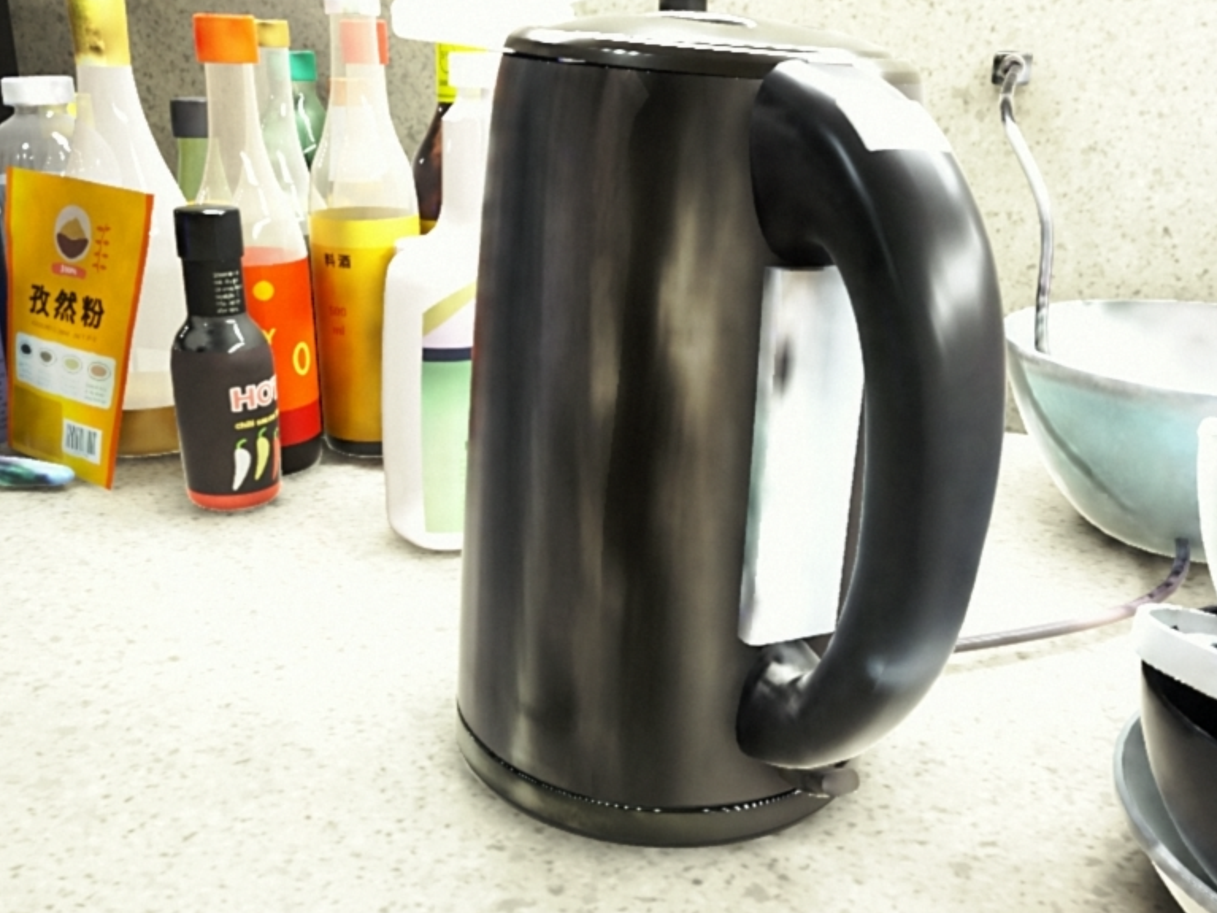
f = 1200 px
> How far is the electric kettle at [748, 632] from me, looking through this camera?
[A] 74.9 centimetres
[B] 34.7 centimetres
[B] 34.7 centimetres
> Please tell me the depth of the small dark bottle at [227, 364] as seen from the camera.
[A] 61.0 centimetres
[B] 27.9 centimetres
[A] 61.0 centimetres
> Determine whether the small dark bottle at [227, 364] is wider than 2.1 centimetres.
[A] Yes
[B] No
[A] Yes
